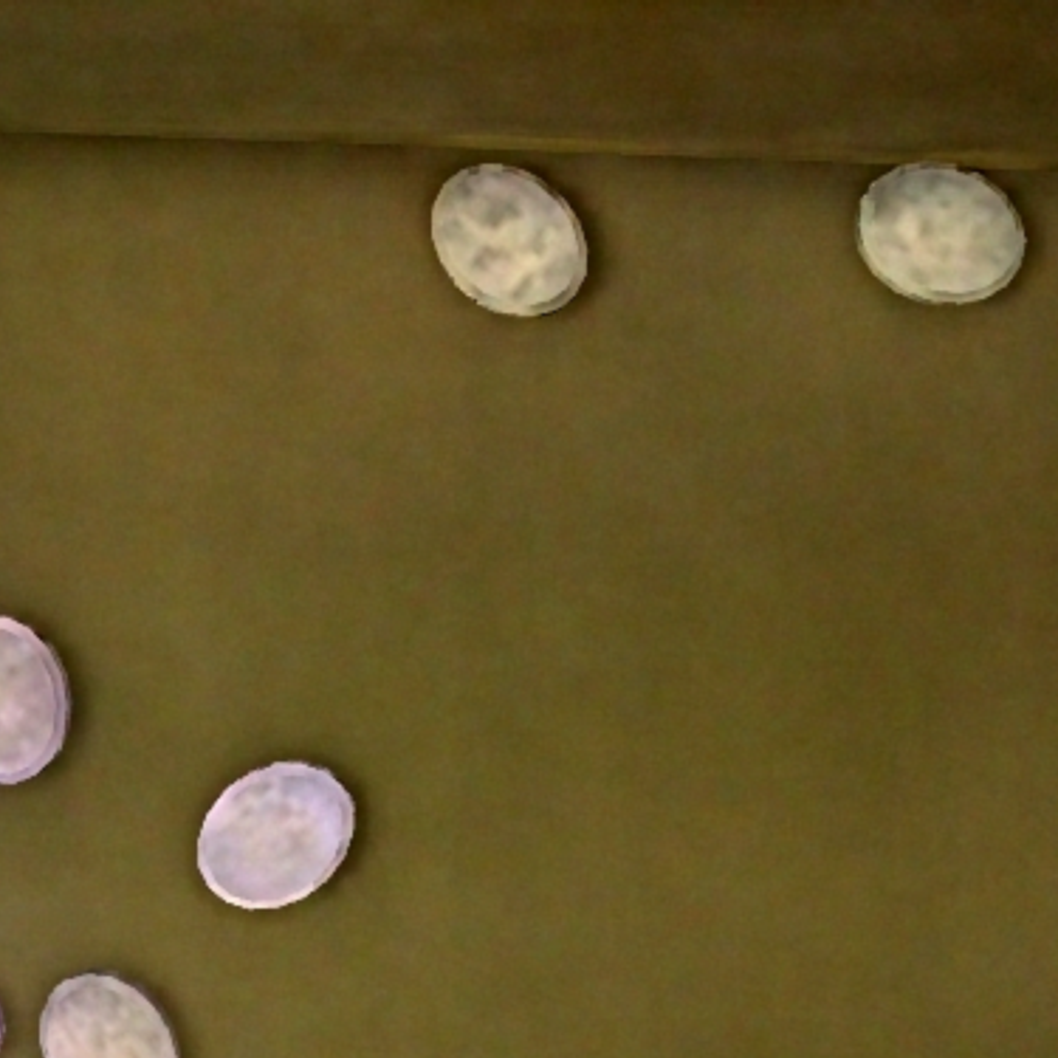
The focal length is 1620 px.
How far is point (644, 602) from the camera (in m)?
0.122
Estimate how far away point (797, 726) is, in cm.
12.3
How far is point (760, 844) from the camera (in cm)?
12.4
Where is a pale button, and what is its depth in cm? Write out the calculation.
Location: (297, 813)
Opposite edges: (217, 893), (335, 776)
Size in the image = √((335 − 217)² + (893 − 776)²) = 166 px
True size ≈ 1.3 cm
Depth = focal length × true size / size in the image = 1620 × 1.3 / 166 = 12.7 cm
